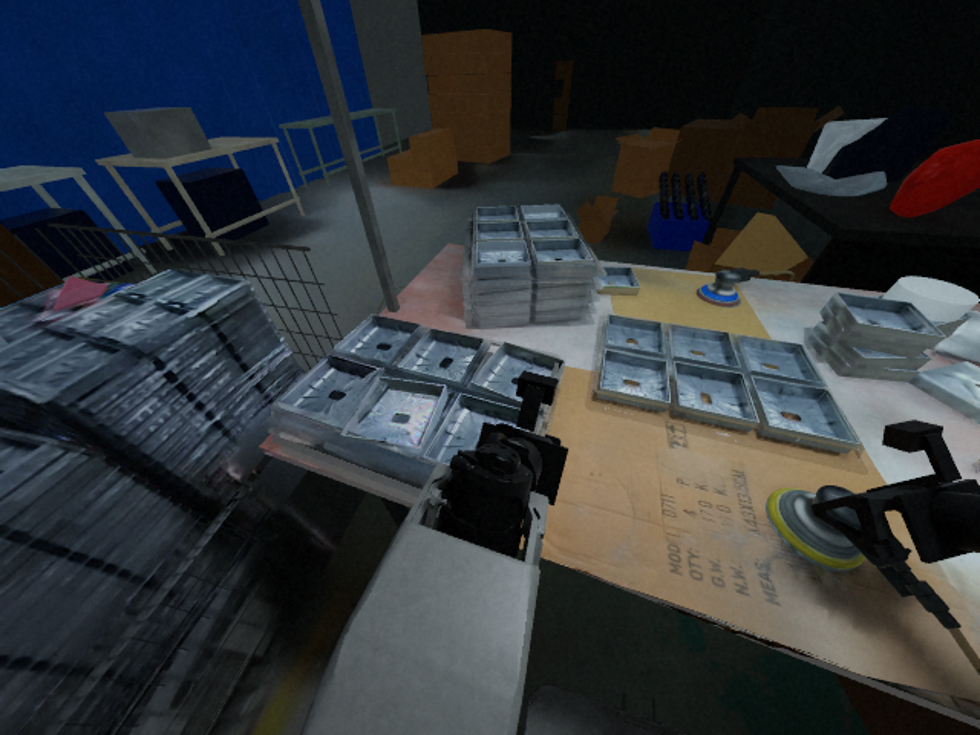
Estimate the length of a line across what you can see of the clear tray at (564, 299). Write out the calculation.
Real size: about 35.2 cm
Edges: (464, 300), (598, 295)
Apparent size = sqrt((598 - 464)^2 + (300 - 295)^2) = 134 px
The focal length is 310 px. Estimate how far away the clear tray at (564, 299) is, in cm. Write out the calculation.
Depth = focal length * real size / apparent size = 310 * 35.2 / 134 = 81.4 cm
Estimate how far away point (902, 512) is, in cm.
33.4
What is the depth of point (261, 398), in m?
0.959
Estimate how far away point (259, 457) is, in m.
0.988
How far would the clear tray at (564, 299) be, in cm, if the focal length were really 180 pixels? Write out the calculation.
Depth = focal length * real size / apparent size = 180 * 35.2 / 134 = 47.3 cm
